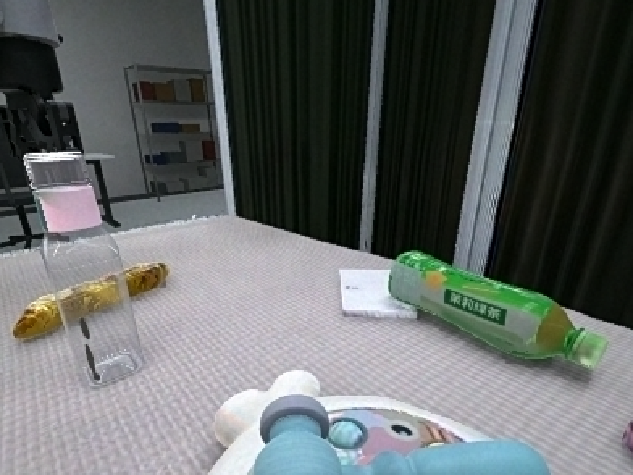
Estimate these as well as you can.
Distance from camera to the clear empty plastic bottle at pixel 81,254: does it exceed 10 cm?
Yes.
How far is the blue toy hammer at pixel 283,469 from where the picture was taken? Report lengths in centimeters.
~12.5 cm.
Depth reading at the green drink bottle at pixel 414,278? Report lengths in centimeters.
~42.8 cm.
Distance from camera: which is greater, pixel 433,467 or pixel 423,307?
Pixel 423,307.
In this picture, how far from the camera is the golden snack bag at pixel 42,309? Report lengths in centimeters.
~40.7 cm.
